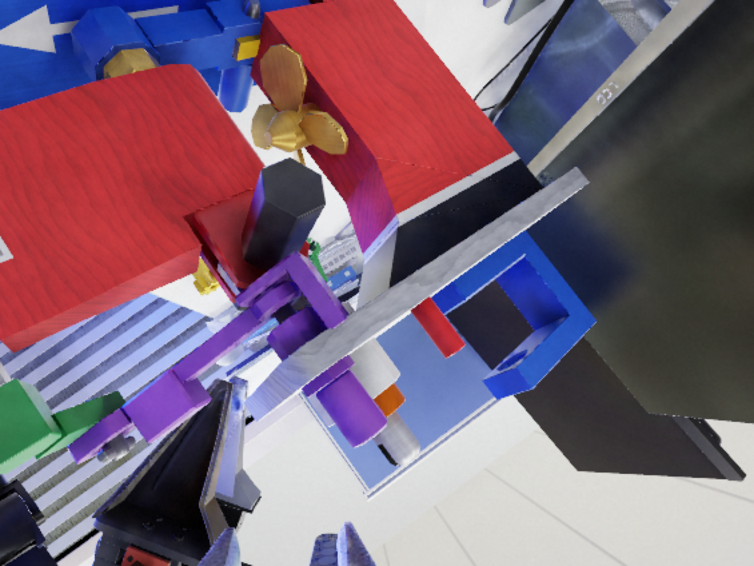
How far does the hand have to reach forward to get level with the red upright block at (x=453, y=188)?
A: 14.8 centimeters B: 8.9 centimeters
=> A: 14.8 centimeters
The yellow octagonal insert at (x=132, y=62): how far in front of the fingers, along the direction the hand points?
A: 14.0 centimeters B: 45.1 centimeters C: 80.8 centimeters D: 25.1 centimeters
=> A: 14.0 centimeters
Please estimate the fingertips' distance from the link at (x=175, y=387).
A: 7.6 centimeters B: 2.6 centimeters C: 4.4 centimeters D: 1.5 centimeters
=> A: 7.6 centimeters
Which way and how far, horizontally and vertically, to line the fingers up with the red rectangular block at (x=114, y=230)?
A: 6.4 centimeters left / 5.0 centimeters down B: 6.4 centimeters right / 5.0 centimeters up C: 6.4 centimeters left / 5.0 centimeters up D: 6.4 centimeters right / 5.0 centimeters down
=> C: 6.4 centimeters left / 5.0 centimeters up
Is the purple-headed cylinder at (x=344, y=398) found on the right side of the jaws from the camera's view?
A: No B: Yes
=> B: Yes
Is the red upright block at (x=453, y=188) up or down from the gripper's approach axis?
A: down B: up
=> B: up
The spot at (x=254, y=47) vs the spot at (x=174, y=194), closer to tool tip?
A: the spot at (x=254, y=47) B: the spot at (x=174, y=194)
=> B: the spot at (x=174, y=194)
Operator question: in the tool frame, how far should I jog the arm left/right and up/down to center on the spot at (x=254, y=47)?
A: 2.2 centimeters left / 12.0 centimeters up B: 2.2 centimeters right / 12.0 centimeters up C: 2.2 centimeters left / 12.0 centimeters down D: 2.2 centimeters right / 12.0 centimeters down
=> A: 2.2 centimeters left / 12.0 centimeters up
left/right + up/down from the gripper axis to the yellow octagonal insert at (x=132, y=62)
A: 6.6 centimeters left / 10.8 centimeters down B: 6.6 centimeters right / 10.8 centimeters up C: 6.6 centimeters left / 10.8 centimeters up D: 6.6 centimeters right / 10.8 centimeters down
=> C: 6.6 centimeters left / 10.8 centimeters up
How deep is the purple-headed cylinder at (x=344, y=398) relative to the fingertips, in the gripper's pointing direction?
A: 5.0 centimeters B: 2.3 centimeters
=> A: 5.0 centimeters
